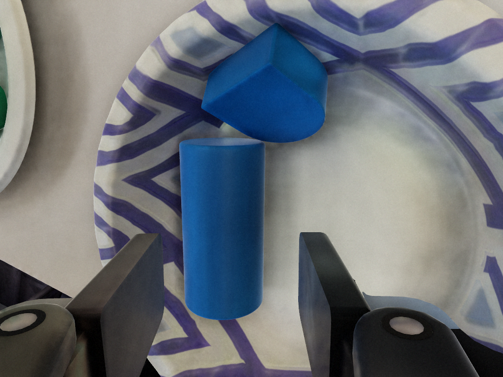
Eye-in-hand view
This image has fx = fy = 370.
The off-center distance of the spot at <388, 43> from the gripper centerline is 0.04 m right.
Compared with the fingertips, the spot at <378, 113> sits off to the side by 0.04 m right.
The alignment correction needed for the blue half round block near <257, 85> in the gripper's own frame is 0.01 m right and 0.05 m up.
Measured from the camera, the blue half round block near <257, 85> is 0.10 m away.
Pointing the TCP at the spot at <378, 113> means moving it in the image up.
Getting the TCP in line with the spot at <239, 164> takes 0.00 m right and 0.02 m up.
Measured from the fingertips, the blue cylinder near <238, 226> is 0.03 m away.
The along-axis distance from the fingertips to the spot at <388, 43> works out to 0.01 m.
